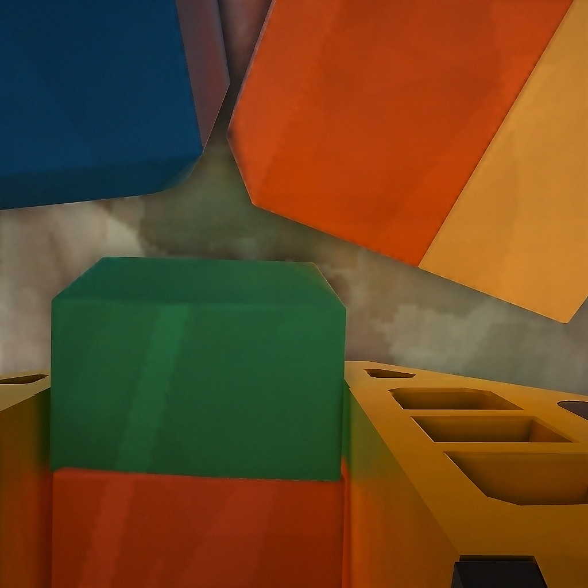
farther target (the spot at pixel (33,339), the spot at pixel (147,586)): spot at pixel (33,339)
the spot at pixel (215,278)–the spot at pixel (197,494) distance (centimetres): 2.4
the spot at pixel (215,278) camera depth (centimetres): 7.2
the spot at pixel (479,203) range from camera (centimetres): 6.6
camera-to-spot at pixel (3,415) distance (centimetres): 6.3
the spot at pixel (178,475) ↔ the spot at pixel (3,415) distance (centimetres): 1.9
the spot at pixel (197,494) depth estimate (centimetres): 7.1
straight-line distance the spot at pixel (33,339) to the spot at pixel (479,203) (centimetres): 8.2
